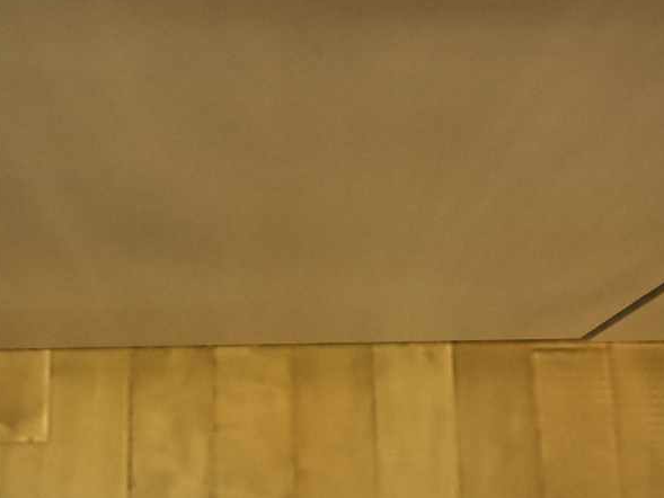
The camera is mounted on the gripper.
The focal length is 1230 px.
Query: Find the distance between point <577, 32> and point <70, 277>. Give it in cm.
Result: 33.7 centimeters
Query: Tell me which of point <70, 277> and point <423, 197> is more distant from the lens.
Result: point <70, 277>
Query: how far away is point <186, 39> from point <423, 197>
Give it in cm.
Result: 17.5 centimeters
